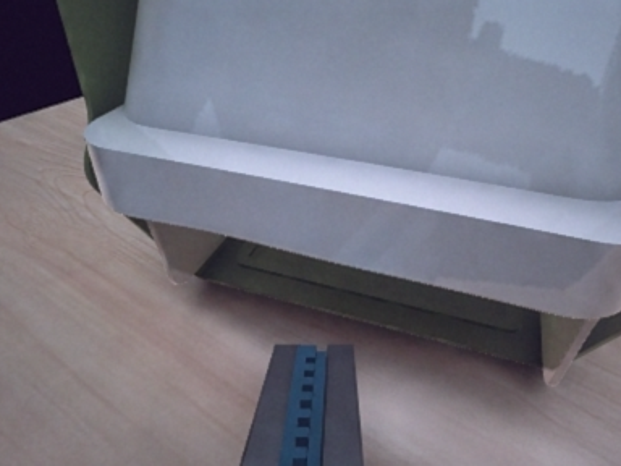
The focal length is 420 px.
I wonder if the spot at pixel <122, 350> is further away from the camera than the spot at pixel <322, 400>.
Answer:
Yes.
I wonder if the spot at pixel <246, 136> is further away from the camera than the spot at pixel <50, 0>.
Answer:
No.
I wonder if the spot at pixel <345, 356> is further away from the camera than the spot at pixel <484, 301>.
Answer:
No.
From where this photo was taken, how far away is the spot at pixel <419, 114>?
Answer:
3.4 in.
Estimate the true distance between the spot at pixel <484, 301> and the spot at pixel <322, 400>.
Answer:
4.2 in.
